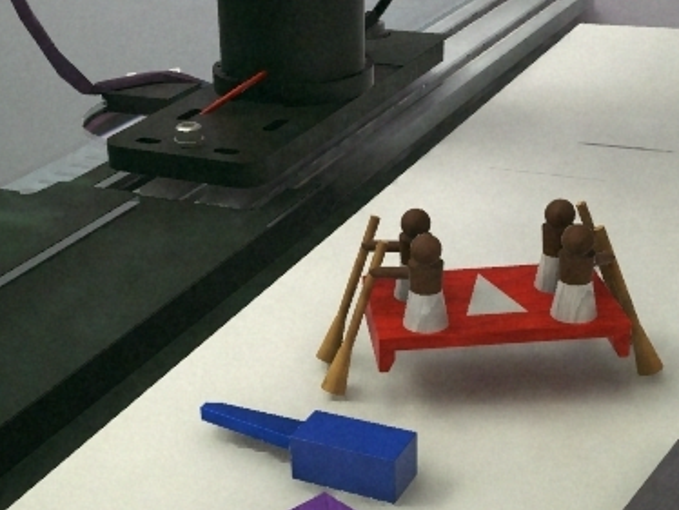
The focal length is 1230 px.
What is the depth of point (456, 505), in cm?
28.3
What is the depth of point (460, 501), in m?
0.285
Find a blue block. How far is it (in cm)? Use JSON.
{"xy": [340, 443], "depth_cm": 28.7}
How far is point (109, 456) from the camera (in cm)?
31.2
